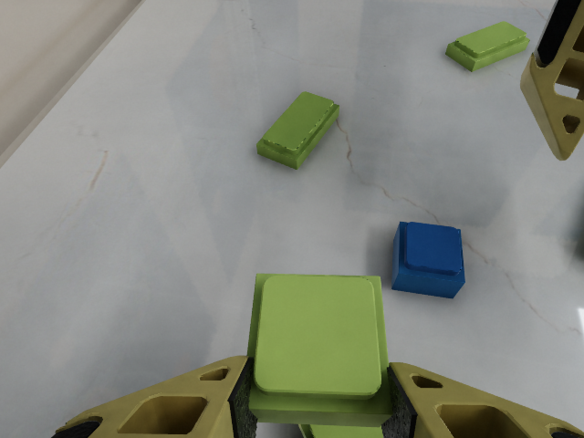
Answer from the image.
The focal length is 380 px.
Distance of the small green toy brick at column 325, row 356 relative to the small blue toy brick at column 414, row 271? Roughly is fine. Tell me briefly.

Somewhere around 12 centimetres.

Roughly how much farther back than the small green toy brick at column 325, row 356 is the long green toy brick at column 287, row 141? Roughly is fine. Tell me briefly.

Around 17 centimetres, I think.

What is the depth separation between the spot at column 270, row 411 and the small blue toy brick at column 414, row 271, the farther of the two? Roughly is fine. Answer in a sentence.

My estimate is 10 centimetres.

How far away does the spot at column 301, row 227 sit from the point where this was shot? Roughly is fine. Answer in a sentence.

The spot at column 301, row 227 sits about 23 centimetres away.

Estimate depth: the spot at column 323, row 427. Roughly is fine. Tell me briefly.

Depth: 14 centimetres.

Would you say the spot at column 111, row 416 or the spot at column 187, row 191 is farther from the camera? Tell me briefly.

The spot at column 187, row 191, by depth.

